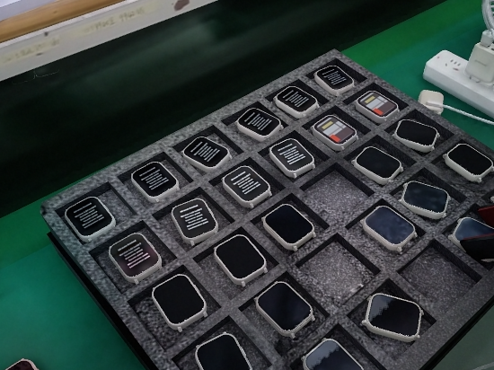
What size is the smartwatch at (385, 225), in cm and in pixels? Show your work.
Actual size ≈ 4.8 cm
Endpoints: (370, 213), (407, 242)
Size in pixels = √((407 - 370)² + (242 - 213)²) = 47 px
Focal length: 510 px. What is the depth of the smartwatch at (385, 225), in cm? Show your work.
Depth = focal length × actual size / size in pixels = 510 × 4.8 / 47 = 52.1 cm
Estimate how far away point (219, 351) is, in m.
0.43
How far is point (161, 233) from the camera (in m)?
0.50
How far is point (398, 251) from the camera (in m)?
0.51
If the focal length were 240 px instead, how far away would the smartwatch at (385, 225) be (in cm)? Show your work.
Depth = focal length × actual size / size in pixels = 240 × 4.8 / 47 = 24.5 cm
